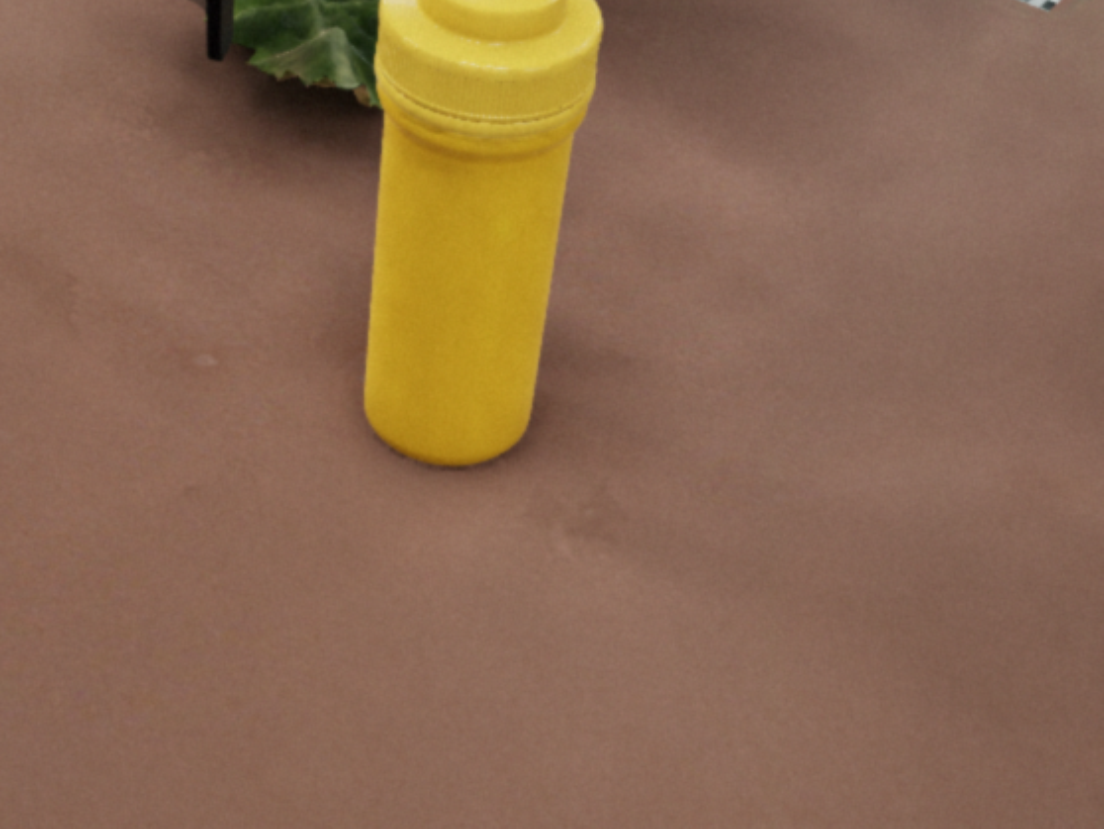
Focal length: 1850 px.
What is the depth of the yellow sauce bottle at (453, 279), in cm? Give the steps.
Actual size ≈ 5.7 cm
Edges: (374, 270), (549, 290)
Size in the image = sqrt((549 - 374)^2 + (290 - 270)^2) = 176 px
Depth = focal length * actual size / size in the image = 1850 * 5.7 / 176 = 59.9 cm
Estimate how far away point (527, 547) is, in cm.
60.3
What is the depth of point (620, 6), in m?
0.869
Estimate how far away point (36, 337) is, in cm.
65.8
